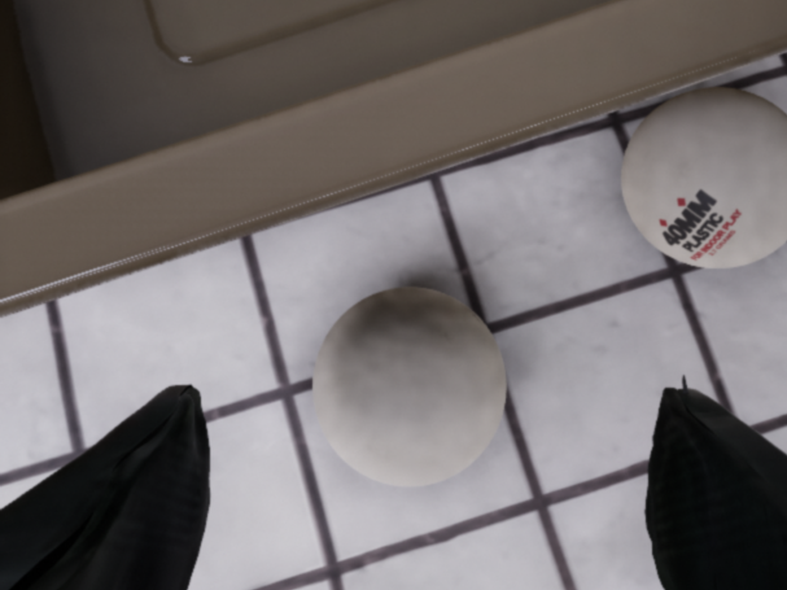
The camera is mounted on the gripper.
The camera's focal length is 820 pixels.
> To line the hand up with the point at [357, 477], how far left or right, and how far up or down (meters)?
Left: 0.016 metres / down: 0.049 metres.
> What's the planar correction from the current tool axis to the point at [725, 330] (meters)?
Right: 0.070 metres / down: 0.020 metres.
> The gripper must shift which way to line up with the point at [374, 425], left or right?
Left.
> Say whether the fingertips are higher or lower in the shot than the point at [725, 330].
Lower.
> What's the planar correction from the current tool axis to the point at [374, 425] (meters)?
Left: 0.011 metres / down: 0.018 metres.
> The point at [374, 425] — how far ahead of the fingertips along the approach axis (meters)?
0.030 metres.
